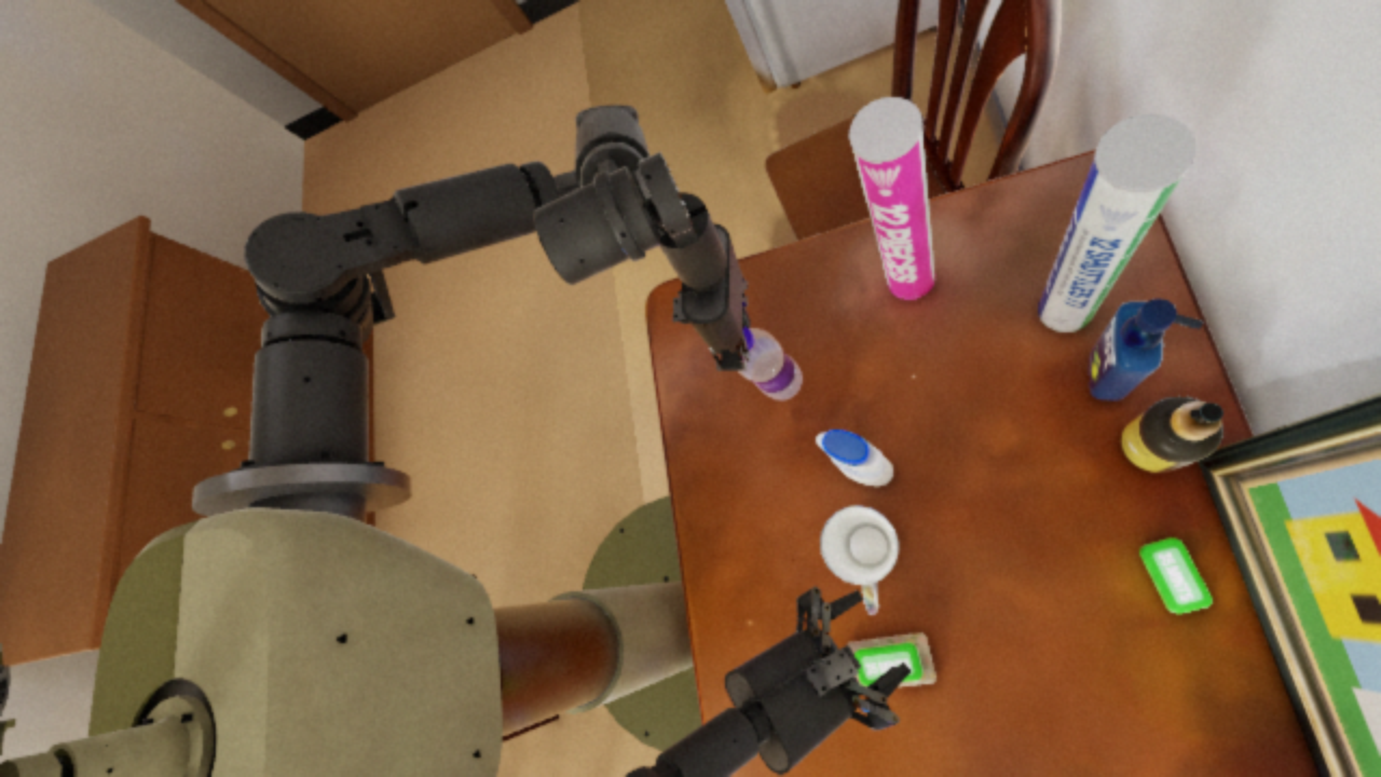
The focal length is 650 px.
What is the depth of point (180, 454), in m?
1.750
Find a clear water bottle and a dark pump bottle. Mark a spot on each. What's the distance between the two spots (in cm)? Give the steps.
Clear water bottle: at (767, 370), depth ≈ 83.0 cm
Dark pump bottle: at (1151, 443), depth ≈ 72.5 cm
Offset in the image plane ≈ 42.5 cm
Depth offset = 83.0 − 72.5 = 10.5 cm
Distance = √(offset in the image plane² + depth offset²) = √(42.5² + 10.5²) = 43.8 cm
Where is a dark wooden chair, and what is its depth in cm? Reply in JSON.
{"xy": [1015, 35], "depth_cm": 92.8}
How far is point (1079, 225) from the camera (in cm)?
63.9
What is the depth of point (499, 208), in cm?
63.4
